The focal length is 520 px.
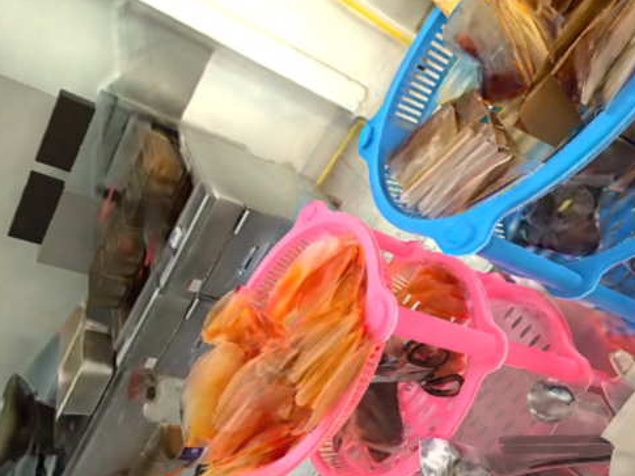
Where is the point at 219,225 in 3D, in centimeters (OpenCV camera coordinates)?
(-33.8, -4.2, 173.3)

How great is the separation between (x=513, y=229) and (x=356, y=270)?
19.7cm

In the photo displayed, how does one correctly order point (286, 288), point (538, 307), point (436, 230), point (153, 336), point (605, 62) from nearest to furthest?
1. point (605, 62)
2. point (436, 230)
3. point (286, 288)
4. point (538, 307)
5. point (153, 336)

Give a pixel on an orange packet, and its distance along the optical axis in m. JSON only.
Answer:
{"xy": [430, 287], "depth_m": 0.551}

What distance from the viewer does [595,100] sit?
320mm

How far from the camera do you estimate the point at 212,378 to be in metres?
0.524

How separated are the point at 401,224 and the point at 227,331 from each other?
0.233 meters

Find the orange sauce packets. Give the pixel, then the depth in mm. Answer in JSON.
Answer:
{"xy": [270, 419], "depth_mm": 467}

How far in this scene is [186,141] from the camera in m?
2.021

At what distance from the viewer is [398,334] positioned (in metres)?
0.407

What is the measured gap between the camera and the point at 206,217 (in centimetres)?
168.9

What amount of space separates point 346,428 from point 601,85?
43.4 cm

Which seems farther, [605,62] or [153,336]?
[153,336]

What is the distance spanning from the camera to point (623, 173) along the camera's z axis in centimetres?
44.7

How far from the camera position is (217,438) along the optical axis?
0.465 metres

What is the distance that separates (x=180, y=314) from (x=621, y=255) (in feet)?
5.443

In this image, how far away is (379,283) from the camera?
0.412 metres

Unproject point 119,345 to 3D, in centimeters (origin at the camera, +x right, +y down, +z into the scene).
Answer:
(-77.7, 42.5, 195.4)

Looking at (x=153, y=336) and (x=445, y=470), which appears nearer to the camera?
(x=445, y=470)
